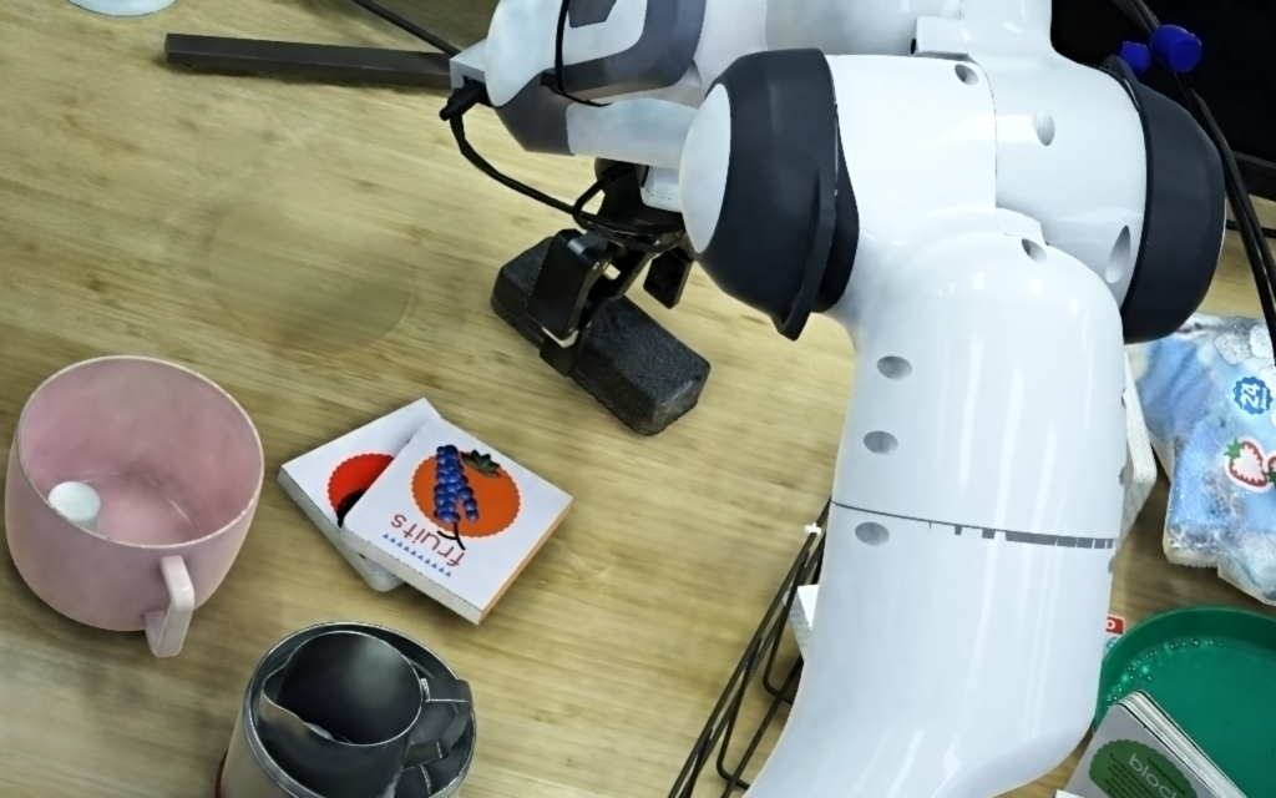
Q1. How broad is the white book at (434,516) (m)?
A1. The white book at (434,516) measures 0.09m across.

Q2. How far back from the lens is the pink container at (156,539) (m)?
A2. The pink container at (156,539) lies at roughly 2.12m from the camera.

Q3. please estimate depth for the black wire holder at (776,631)
(in m)
A3. The image puts the black wire holder at (776,631) at a depth of 2.13m.

